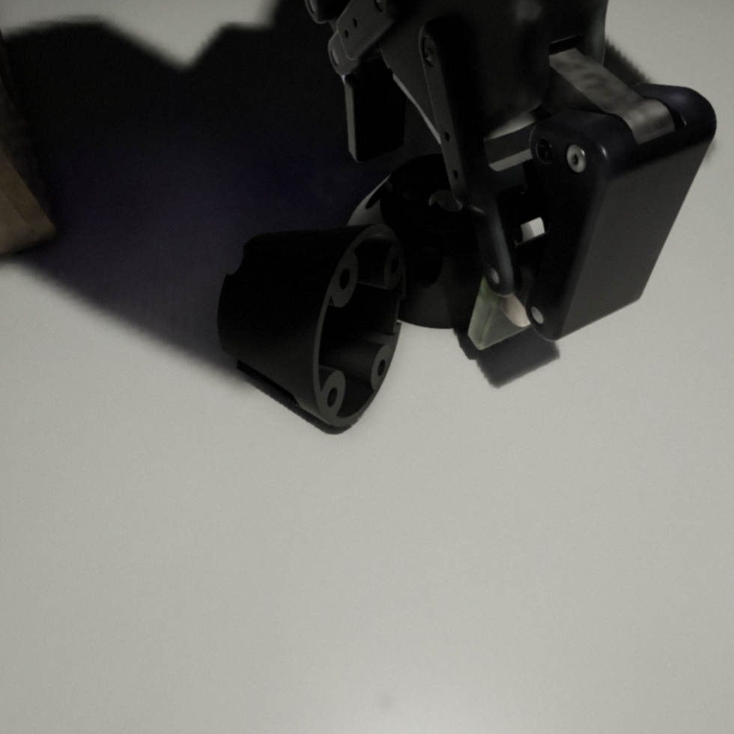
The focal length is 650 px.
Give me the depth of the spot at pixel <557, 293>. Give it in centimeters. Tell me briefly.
Depth: 14.8 centimeters.
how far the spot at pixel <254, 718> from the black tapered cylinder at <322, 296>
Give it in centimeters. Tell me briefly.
Just about 11.7 centimeters.
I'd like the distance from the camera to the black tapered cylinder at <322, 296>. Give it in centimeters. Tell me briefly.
17.1 centimeters, roughly.
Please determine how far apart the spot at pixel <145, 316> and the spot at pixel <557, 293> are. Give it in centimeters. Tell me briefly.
Around 15.3 centimeters.
